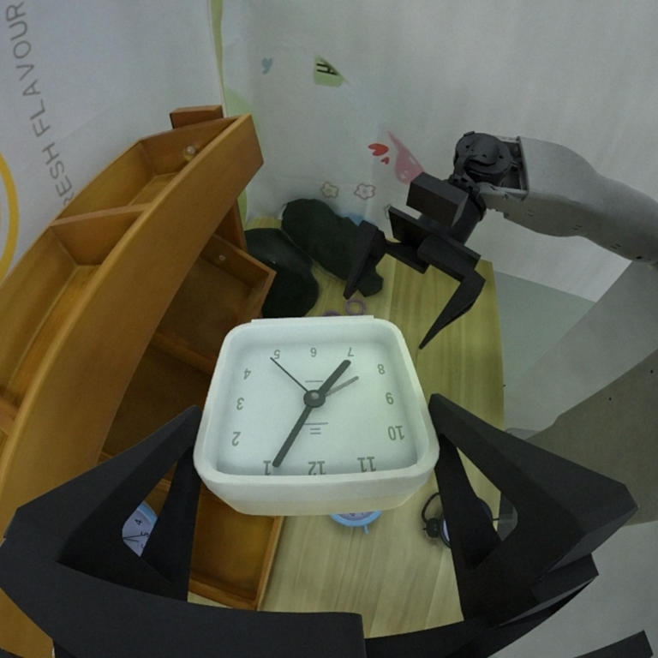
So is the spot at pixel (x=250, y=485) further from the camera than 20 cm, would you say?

Nope

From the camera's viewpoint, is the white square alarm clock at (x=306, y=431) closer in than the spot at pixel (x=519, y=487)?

Nope

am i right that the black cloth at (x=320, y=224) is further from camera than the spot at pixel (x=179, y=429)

Yep

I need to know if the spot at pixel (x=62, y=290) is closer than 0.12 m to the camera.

Nope

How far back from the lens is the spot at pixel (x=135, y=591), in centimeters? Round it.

Roughly 3 cm.

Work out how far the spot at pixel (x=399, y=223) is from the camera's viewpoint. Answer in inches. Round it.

13 in, roughly.

